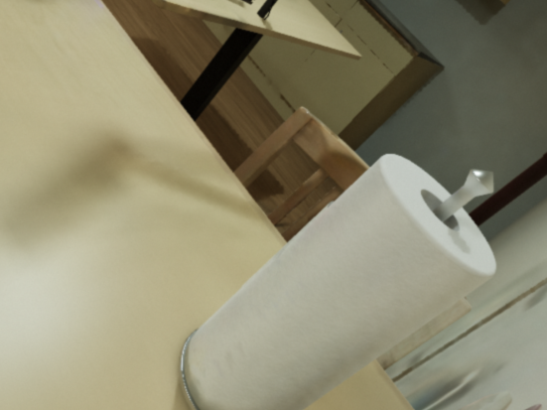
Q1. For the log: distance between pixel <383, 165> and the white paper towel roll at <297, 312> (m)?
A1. About 0.134 metres.

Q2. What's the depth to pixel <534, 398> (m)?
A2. About 0.690 metres.

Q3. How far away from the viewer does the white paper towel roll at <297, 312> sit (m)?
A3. About 0.414 metres.

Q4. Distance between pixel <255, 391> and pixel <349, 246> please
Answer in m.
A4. About 0.163 metres.

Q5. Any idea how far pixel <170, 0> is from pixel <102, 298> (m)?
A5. About 0.731 metres.

